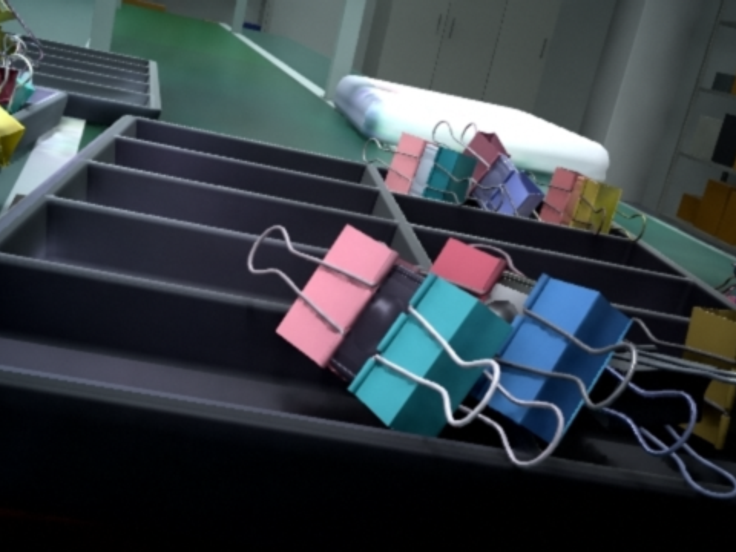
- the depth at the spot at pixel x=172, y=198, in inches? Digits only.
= 24.2
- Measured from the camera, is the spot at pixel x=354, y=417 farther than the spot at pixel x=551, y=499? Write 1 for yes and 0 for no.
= 1
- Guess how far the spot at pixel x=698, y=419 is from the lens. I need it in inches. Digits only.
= 14.3
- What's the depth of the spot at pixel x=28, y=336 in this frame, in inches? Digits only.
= 15.5
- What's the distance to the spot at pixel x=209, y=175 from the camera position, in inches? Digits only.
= 28.5
